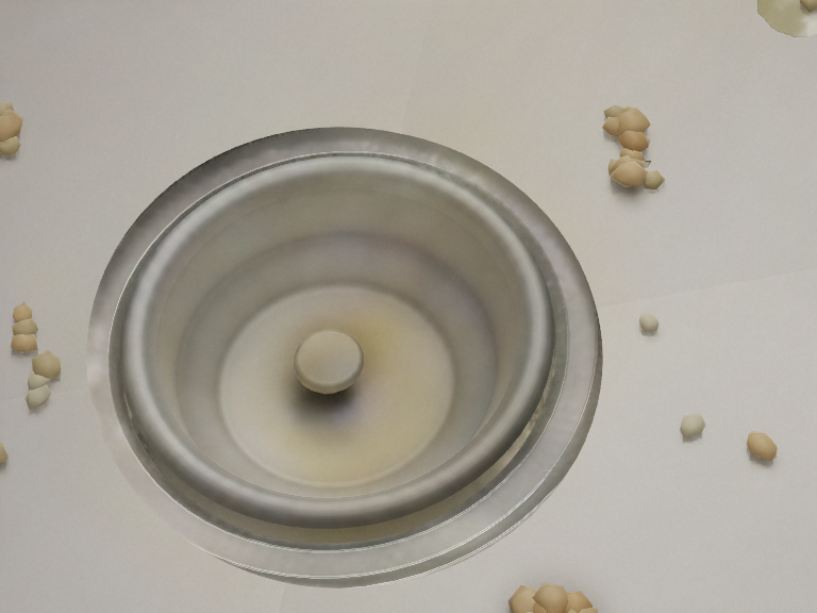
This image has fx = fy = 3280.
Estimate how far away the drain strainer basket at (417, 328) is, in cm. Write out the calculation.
True span ≈ 7.8 cm
Edges: (120, 342), (554, 342)
Apparent span = 554 − 120 = 434 px
Depth = focal length × true span ÷ apparent span = 3280 × 7.8 ÷ 434 = 58.9 cm
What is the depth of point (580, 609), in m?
0.556
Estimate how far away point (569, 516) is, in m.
0.569
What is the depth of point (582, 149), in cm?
60.4
